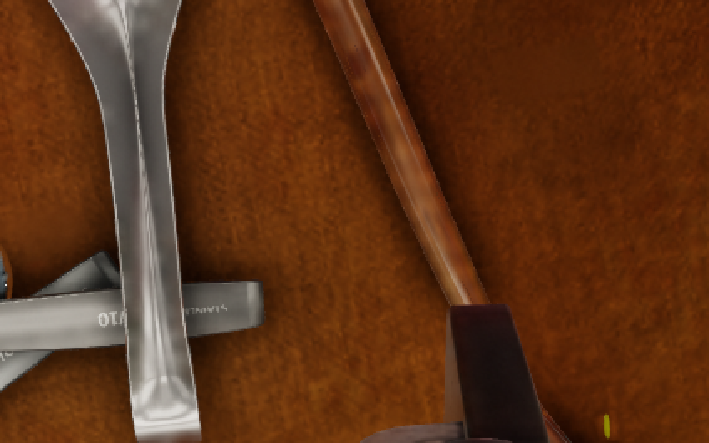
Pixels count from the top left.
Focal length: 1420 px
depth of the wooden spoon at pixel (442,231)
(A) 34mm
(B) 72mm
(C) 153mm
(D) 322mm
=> D
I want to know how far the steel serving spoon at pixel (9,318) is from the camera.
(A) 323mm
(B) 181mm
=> A
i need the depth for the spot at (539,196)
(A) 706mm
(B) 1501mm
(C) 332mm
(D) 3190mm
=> C
